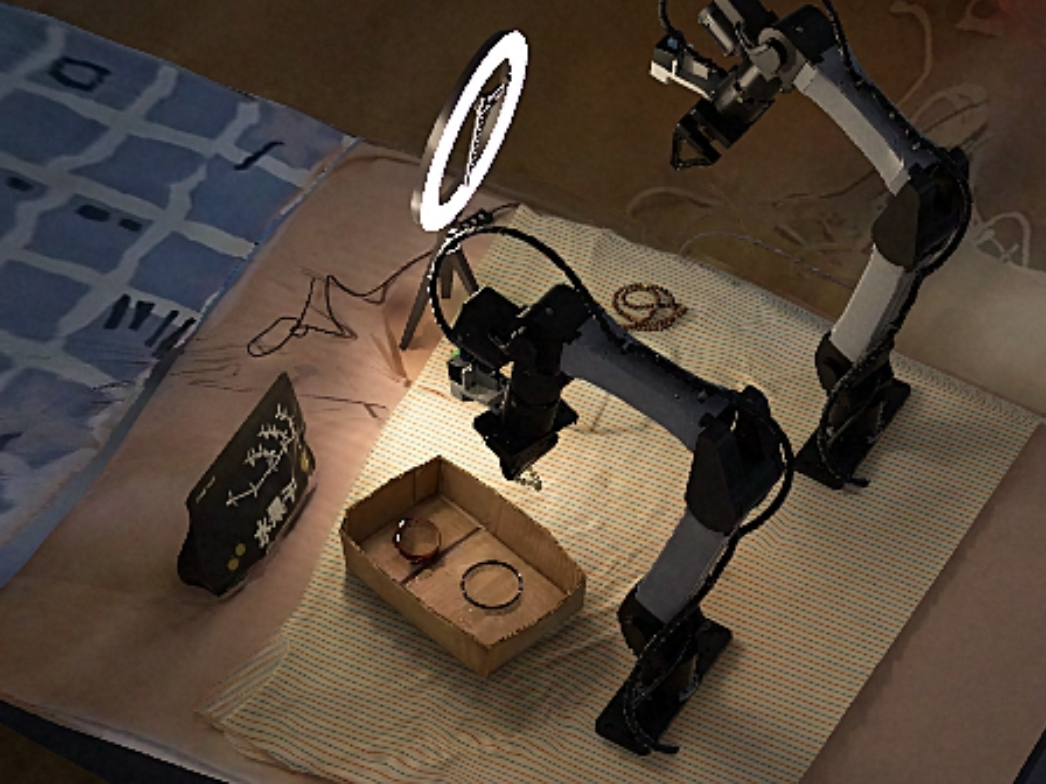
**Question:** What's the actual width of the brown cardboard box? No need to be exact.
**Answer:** 0.2m

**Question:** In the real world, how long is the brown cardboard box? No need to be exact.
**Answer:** 0.3m

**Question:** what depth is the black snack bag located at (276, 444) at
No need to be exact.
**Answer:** 3.3m

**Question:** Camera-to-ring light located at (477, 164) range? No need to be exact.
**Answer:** 3.5m

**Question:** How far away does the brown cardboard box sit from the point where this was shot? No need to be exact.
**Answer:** 3.4m

